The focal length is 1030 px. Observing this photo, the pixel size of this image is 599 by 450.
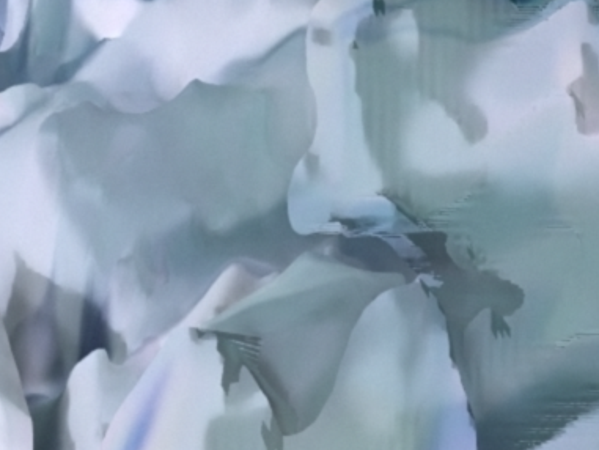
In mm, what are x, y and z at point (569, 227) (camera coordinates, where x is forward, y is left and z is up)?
(209, -55, 0)

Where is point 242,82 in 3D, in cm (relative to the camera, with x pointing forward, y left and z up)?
(24.8, 1.3, 3.4)

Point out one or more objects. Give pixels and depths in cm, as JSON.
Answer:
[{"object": "small white scrap", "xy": [7, 420], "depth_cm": 23.4}]

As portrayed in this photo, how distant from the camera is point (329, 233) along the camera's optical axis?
0.222 meters

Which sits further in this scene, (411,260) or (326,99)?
(326,99)

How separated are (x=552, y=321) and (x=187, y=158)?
89 mm

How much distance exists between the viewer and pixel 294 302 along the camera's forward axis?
18.7 cm

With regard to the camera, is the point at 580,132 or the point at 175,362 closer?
the point at 175,362

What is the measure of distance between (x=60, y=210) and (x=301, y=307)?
7.5 centimetres

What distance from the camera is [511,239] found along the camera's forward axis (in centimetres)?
21.8

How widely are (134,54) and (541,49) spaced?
0.326 feet

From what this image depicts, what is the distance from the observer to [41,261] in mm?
258

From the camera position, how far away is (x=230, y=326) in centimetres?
19.2

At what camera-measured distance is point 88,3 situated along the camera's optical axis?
0.891ft

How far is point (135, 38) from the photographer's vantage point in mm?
260

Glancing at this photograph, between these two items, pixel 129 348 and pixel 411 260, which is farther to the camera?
pixel 129 348

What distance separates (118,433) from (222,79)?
0.332ft

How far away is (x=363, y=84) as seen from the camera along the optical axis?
0.764 ft
